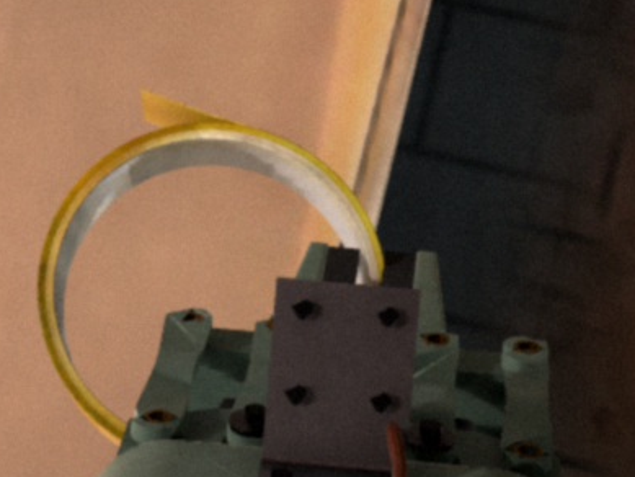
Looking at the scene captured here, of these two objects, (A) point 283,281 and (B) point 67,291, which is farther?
(B) point 67,291

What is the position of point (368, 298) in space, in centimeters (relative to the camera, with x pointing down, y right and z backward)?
(1.1, 0.9, -44.5)

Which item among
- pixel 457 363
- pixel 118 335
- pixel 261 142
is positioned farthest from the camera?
pixel 118 335

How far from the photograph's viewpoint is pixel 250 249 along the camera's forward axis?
27.31 inches

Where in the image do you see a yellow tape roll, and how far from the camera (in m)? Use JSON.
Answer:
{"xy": [250, 149], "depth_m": 0.570}

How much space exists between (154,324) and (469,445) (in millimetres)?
224

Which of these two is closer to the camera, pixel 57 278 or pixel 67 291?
pixel 57 278

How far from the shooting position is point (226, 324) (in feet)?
2.26

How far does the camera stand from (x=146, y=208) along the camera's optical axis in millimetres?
697

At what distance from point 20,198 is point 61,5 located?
0.196 feet

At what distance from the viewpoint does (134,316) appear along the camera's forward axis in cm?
69.1

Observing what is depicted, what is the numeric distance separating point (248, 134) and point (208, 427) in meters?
0.10

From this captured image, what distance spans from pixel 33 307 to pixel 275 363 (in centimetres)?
25.8

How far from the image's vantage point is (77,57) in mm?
706

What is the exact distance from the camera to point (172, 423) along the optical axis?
47.3cm

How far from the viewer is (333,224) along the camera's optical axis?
59.6 cm

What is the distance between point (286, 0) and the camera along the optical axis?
708 mm

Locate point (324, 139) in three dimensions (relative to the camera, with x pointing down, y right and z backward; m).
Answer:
(-0.029, 0.002, -0.699)
